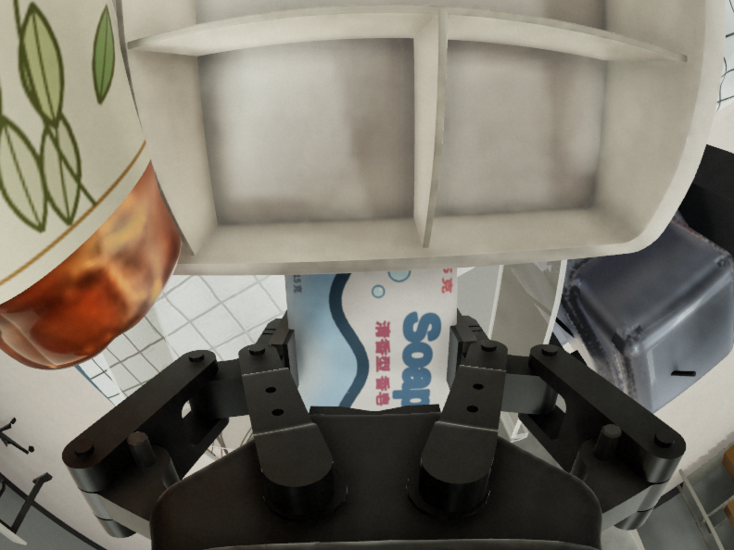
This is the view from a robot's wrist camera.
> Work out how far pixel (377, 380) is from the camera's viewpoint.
About 13.3 cm
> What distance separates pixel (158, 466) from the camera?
About 6.8 cm
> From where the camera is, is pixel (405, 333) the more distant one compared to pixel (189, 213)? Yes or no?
Yes
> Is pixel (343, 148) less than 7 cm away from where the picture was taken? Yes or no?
No
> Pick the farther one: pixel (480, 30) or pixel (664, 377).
Pixel (664, 377)
